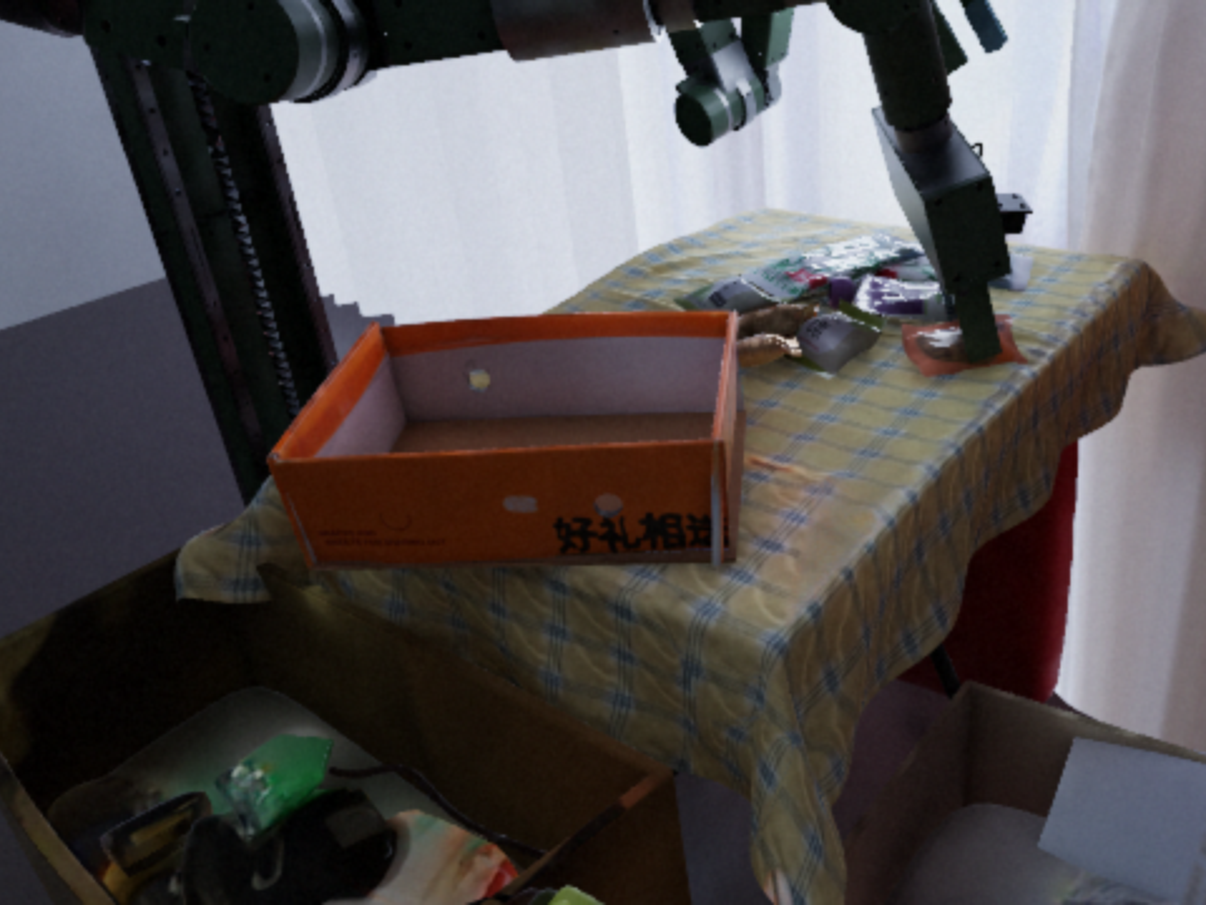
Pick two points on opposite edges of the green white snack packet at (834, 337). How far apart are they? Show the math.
Real size ≈ 4.9 cm
Endpoints: (806, 321), (861, 352)
Size in the image = √((861 − 806)² + (352 − 321)²) = 63 px
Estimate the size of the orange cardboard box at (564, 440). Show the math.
Real size ≈ 28.6 cm
Endpoints: (276, 442), (746, 439)
Size in the image = √((746 − 276)² + (442 − 439)²) = 470 px
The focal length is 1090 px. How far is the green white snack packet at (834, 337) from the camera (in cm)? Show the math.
Distance = focal length × real size ÷ size in the image = 1090 × 4.9 ÷ 63 = 84.8 cm
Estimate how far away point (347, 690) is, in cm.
77.5
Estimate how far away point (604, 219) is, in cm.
187.2
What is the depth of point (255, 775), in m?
0.684
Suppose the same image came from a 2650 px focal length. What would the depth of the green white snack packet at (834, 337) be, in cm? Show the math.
Distance = focal length × real size ÷ size in the image = 2650 × 4.9 ÷ 63 = 206.1 cm
